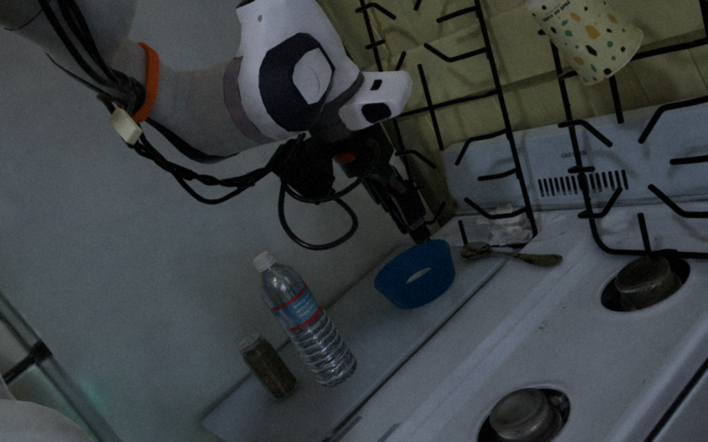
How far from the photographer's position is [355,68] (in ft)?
2.776

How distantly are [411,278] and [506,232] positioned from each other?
0.510ft

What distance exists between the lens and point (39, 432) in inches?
14.68

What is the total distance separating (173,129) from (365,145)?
214 mm

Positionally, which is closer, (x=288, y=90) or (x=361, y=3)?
(x=288, y=90)

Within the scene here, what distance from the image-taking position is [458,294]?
102.0 centimetres

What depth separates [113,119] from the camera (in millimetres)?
556

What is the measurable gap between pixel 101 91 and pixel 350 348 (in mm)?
504

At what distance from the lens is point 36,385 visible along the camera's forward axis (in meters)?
0.999

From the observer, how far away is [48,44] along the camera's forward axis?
599 mm

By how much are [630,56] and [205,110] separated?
1.465ft

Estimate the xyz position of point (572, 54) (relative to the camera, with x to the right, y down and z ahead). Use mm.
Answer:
(234, -179, 821)

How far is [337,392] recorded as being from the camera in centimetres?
96.2

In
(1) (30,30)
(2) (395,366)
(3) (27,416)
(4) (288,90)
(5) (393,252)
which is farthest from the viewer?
(5) (393,252)

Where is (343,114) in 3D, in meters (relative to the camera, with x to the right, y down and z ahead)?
(-0.012, -0.116, 0.831)

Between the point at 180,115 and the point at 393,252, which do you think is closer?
the point at 180,115

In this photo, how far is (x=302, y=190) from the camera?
818 mm
